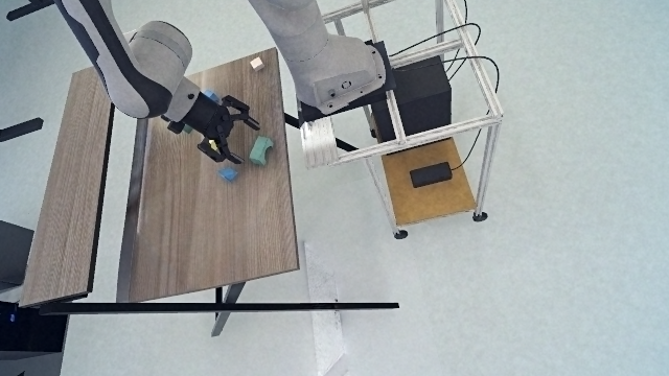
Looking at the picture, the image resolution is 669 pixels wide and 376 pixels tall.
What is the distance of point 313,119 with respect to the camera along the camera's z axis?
910 mm

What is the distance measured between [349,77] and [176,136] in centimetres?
51.0

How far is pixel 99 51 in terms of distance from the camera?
21.28 inches

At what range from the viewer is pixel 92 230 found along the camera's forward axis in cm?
79.0

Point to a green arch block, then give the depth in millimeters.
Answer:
(262, 141), 895 millimeters

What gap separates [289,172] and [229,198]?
155 mm

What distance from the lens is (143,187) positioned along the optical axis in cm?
97.9

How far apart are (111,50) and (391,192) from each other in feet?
3.340

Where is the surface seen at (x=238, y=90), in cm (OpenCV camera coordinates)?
(-26.2, -26.8, 103.0)

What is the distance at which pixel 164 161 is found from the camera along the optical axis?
997 mm

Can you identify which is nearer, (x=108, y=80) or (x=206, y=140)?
(x=108, y=80)

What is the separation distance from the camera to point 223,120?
2.695ft

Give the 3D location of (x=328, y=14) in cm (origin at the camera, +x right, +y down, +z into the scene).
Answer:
(-1.7, -50.6, 109.4)

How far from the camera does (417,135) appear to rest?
85.3cm

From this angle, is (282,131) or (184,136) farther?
(184,136)

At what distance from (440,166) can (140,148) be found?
3.135 ft

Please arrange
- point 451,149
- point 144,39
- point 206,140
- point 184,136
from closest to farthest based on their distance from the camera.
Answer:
point 144,39
point 206,140
point 184,136
point 451,149

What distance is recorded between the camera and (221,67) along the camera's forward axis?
1087 millimetres
